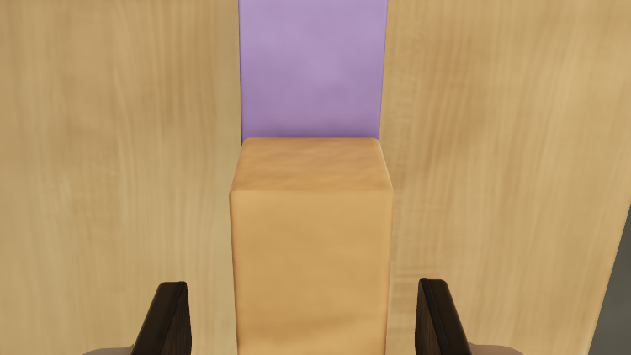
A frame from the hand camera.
distance camera to point (243, 44) - 0.178 m
point (611, 33) lateral offset from the gripper axis - right by 0.153 m
side offset from the gripper to point (243, 44) - left by 0.015 m
